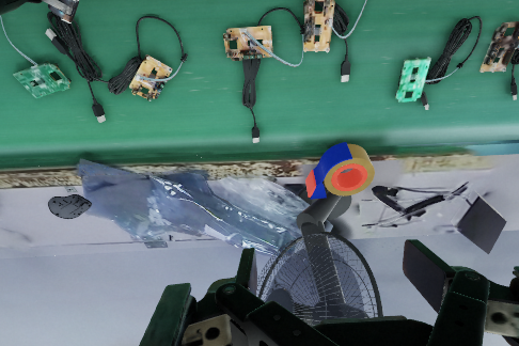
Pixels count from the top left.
Question: Before grasping the dark grey fan located at column 333, row 289, does the gripper need to go left? (Y/N)
Answer: N

Question: Which way is the tan circuit board located at column 160, row 75 from the gripper, left or right? Use a full sentence.
Answer: To line up with the tan circuit board located at column 160, row 75, the gripper must shift left.

Question: How far are the tips of the gripper jaws from the green circuit board located at column 415, row 84 in cm? Roughly is fine. Reply in plain English.
Answer: Straight-line range from the fingertips to the green circuit board located at column 415, row 84: 45 centimeters.

